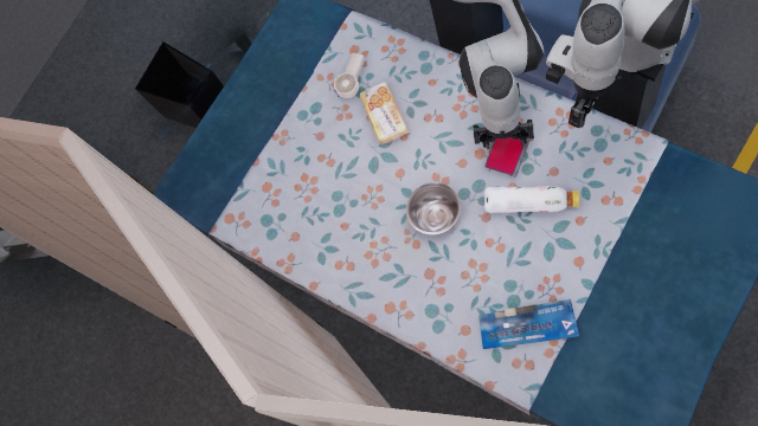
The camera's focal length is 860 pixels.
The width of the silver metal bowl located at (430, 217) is 0.4 ft.
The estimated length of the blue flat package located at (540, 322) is 0.7 ft.
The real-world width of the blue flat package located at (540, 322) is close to 0.3 ft.
